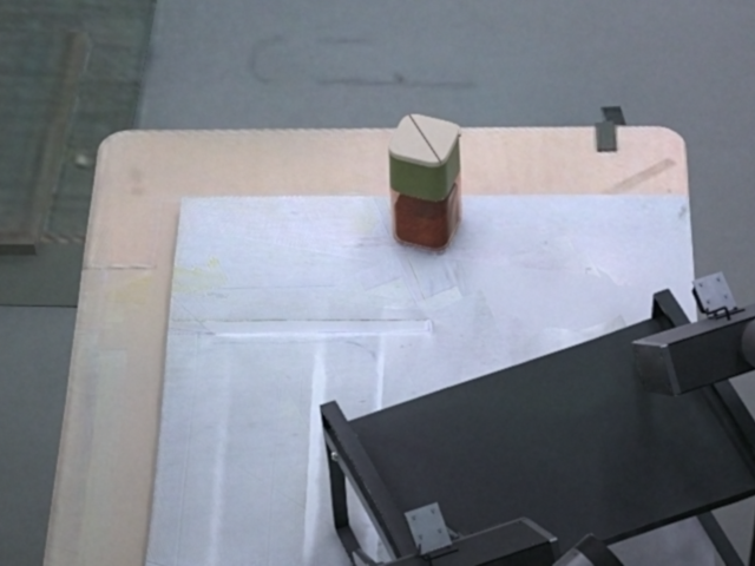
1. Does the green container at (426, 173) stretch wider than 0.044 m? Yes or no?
Yes
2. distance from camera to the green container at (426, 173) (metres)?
2.73 m
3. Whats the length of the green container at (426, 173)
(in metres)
0.14 m
